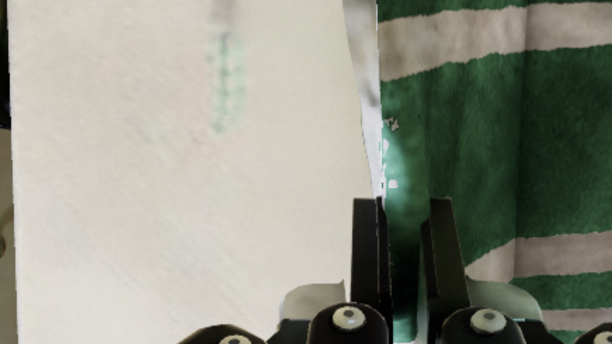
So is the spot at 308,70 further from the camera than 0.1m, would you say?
yes
